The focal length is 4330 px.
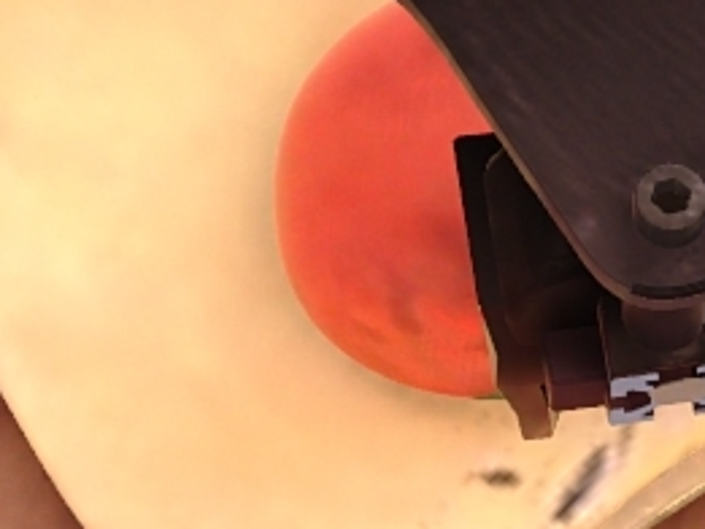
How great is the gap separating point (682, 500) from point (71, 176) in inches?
2.66

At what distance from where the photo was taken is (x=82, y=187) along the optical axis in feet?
1.379

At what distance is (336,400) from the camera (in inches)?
16.12

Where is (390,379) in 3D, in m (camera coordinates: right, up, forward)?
(0.004, -0.011, 0.407)

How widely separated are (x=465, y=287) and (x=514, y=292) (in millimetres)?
79

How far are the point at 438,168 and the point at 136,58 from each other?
4.7cm

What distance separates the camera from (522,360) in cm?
32.4

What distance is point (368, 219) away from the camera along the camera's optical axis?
395 millimetres

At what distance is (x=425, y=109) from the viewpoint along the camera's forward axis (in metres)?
0.392

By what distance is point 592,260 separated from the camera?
29.6 cm

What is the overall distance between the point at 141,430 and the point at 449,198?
4.1cm

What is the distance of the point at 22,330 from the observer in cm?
41.3

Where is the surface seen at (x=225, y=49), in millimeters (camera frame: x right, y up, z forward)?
(-12, 21, 424)

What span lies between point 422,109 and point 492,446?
0.035 m

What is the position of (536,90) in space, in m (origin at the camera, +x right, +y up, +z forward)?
(0.013, 0.012, 0.301)

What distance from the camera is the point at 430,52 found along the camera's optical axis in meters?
0.394

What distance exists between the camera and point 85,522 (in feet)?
1.329
